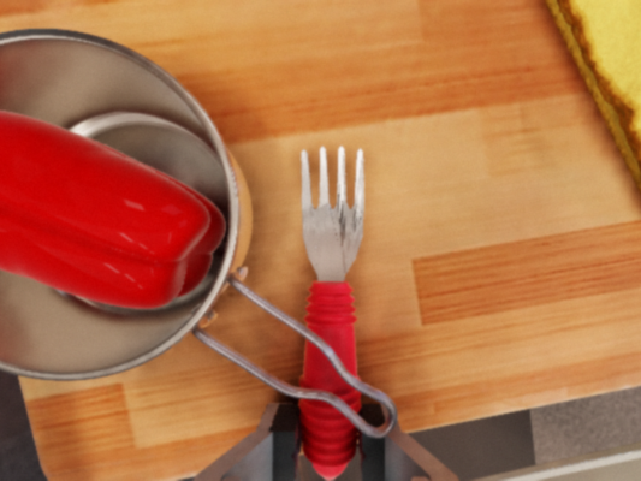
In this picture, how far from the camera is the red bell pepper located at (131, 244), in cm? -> 6.2
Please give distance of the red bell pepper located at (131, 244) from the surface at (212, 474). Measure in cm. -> 6.9
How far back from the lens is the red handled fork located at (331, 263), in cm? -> 9.5
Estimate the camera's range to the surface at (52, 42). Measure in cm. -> 7.2
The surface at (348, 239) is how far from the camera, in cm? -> 9.6
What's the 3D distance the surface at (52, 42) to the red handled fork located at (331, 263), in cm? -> 10.7
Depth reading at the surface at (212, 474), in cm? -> 6.8
